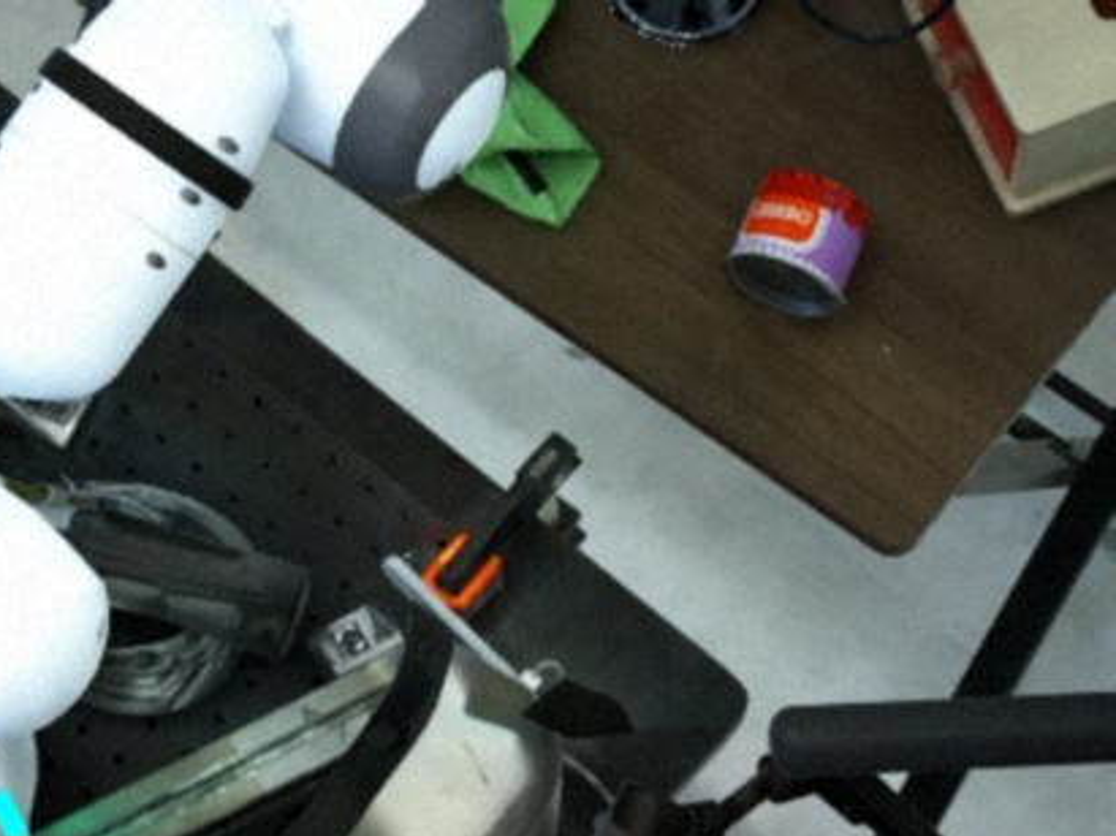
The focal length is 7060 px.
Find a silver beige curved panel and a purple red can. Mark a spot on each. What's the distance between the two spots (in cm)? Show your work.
Silver beige curved panel: at (384, 829), depth ≈ 350.8 cm
Purple red can: at (807, 226), depth ≈ 379.5 cm
Offset in the image plane ≈ 38.8 cm
Depth offset = 379.5 - 350.8 = 28.7 cm
Straight-line distance = sqrt(offset in the image plane^2 + depth offset^2) = sqrt(38.8^2 + 28.7^2) = 48.3 cm
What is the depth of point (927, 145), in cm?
388.3
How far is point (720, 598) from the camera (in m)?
4.54
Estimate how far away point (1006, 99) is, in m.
3.77
